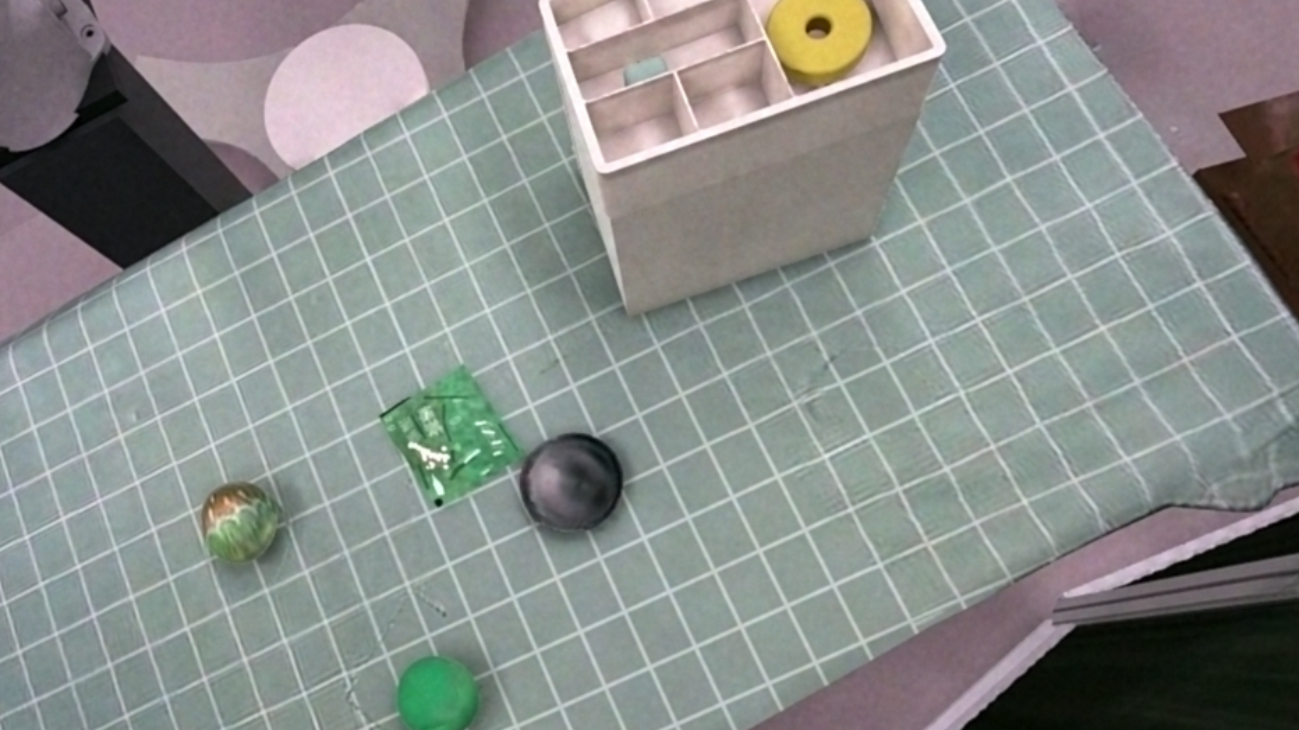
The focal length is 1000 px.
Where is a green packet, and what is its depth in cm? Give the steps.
Location: (448, 440)
Opposite edges: (422, 388), (481, 481)
Apparent size = √((481 − 422)² + (481 − 388)²) = 110 px
True size ≈ 9.9 cm
Distance = focal length × true size / apparent size = 1000 × 9.9 / 110 = 90.0 cm
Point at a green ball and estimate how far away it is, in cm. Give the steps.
Location: (432, 698)
Opposite edges: (395, 697), (479, 697)
Apparent size = 479 − 395 = 84 px
True size ≈ 6.4 cm
Distance = focal length × true size / apparent size = 1000 × 6.4 / 84 = 76.2 cm
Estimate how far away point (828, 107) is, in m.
0.602
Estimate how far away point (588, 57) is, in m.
0.657
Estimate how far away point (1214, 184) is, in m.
1.244
